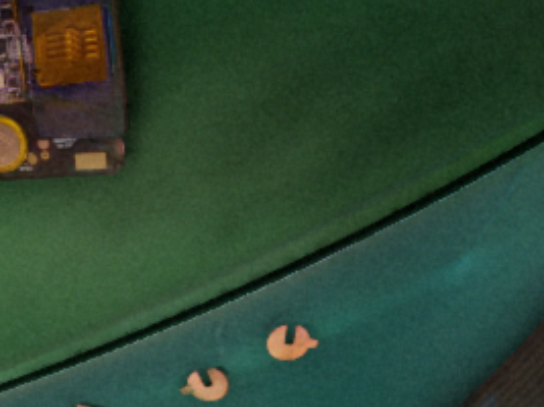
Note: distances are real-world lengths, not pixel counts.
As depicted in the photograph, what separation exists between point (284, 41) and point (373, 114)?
0.04 metres

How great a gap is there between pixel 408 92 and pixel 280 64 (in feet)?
0.16

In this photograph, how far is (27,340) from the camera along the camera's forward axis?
0.721 feet

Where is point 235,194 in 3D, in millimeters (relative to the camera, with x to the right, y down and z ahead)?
(-14, -3, 202)

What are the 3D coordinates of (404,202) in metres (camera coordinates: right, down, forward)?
(0.052, 0.000, 0.210)

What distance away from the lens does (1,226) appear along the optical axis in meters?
0.20

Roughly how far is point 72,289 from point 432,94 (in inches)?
6.37

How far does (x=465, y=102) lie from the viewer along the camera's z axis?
197 mm

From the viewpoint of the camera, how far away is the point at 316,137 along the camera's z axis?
7.75 inches

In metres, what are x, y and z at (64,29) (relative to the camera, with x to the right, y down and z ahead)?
(-0.067, -0.058, 0.164)

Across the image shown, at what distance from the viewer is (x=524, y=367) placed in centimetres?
22.4

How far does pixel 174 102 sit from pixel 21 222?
7.9 cm

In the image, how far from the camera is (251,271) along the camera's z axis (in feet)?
0.70

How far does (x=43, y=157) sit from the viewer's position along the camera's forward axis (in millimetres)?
183

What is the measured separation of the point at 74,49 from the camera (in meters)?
0.17

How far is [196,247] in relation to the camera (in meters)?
0.21
